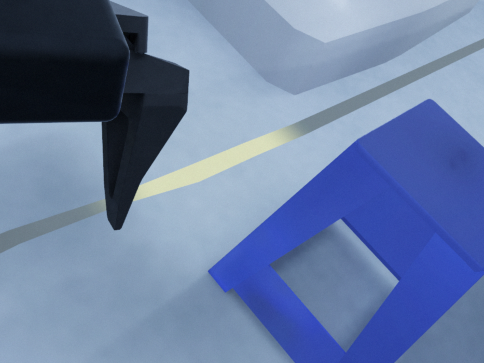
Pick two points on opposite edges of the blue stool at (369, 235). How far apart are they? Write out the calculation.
Physical span ≈ 28.4 cm
Endpoints: (316, 175), (441, 316)
Span in pixels = √((441 - 316)² + (316 - 175)²) = 188 px
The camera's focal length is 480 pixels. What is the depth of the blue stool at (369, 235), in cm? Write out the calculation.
Distance = focal length × physical span / span in pixels = 480 × 28.4 / 188 = 72.5 cm
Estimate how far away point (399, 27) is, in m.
1.656
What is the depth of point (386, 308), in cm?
76.5
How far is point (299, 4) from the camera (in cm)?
135.3
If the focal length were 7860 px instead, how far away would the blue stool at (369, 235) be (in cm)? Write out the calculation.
Distance = focal length × physical span / span in pixels = 7860 × 28.4 / 188 = 1187.4 cm
